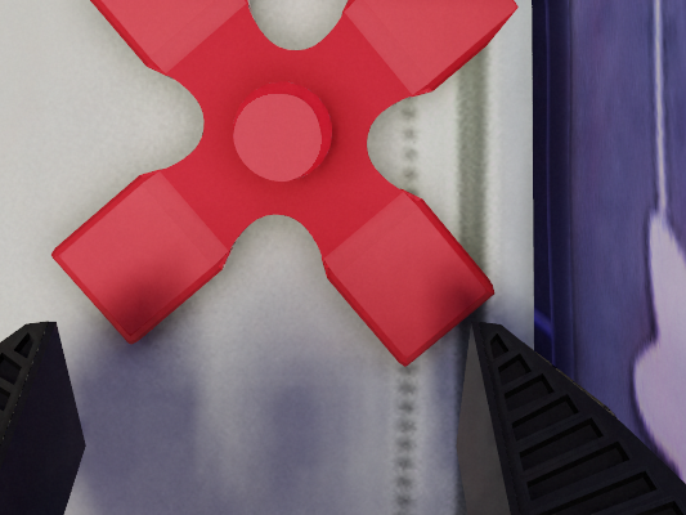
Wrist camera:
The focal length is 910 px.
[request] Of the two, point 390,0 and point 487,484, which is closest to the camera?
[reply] Point 487,484.
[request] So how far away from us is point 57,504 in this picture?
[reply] 134 mm.
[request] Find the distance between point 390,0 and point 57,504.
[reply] 139 mm.
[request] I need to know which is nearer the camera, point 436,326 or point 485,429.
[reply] Point 485,429.
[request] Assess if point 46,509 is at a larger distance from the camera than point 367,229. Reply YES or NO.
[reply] NO.
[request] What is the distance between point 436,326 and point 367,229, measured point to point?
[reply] 30 mm.
